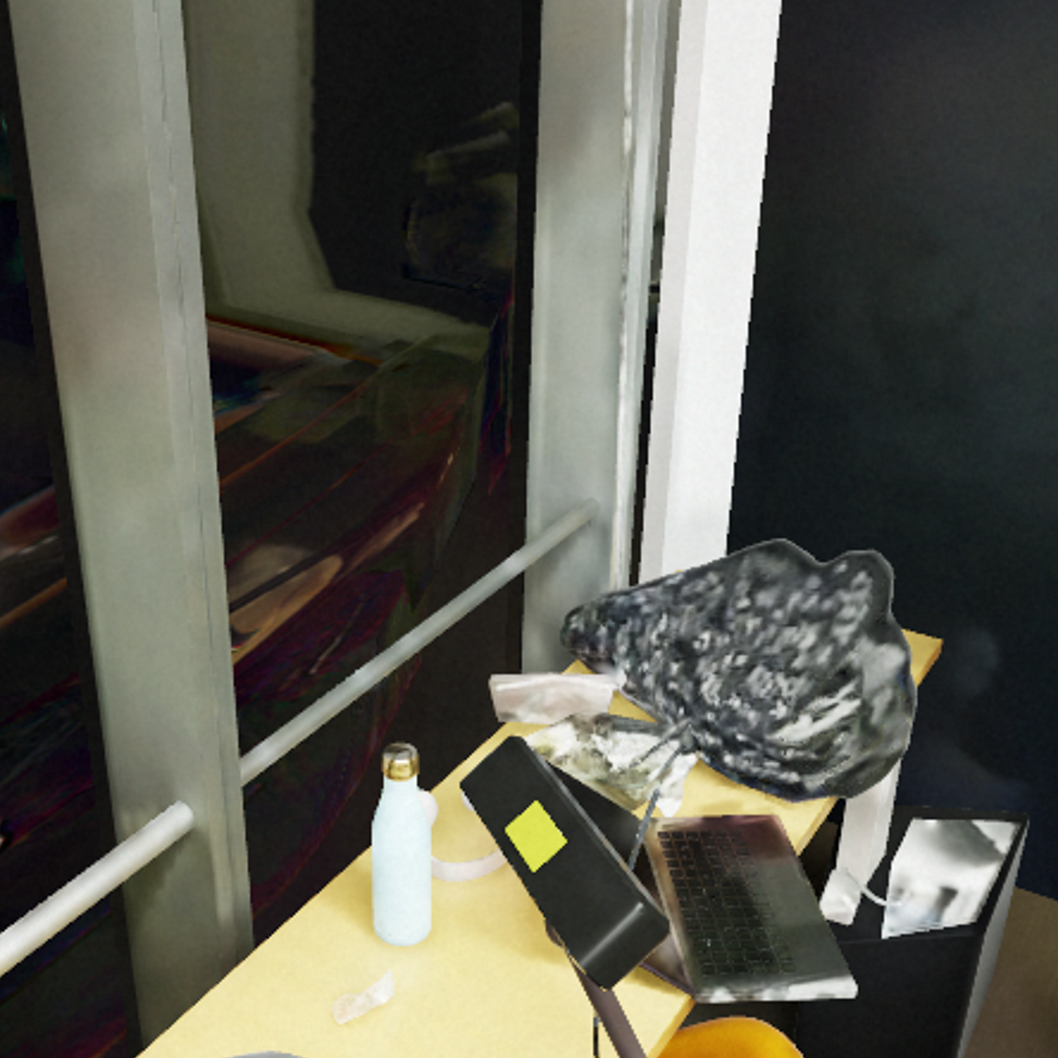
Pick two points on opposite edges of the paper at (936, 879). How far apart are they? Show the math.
Real size ≈ 16.1 cm
Edges: (889, 877), (993, 882)
Apparent size = √((993 − 889)² + (882 − 877)²) = 104 px
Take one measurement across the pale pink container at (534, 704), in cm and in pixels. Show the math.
Real size ≈ 17.1 cm
Edges: (493, 699), (611, 699)
Apparent size = 611 − 493 = 118 px
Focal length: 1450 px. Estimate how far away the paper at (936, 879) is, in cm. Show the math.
Depth = focal length × real size ÷ apparent size = 1450 × 16.1 ÷ 104 = 224.5 cm
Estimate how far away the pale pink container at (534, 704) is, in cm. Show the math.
Depth = focal length × real size ÷ apparent size = 1450 × 17.1 ÷ 118 = 210.1 cm
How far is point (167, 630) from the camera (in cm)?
158.9
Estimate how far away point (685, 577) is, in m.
2.280
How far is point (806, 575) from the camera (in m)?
2.269
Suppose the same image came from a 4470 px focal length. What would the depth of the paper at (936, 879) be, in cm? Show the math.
Depth = focal length × real size ÷ apparent size = 4470 × 16.1 ÷ 104 = 692.0 cm
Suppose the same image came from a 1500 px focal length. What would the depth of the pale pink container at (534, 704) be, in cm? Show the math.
Depth = focal length × real size ÷ apparent size = 1500 × 17.1 ÷ 118 = 217.4 cm
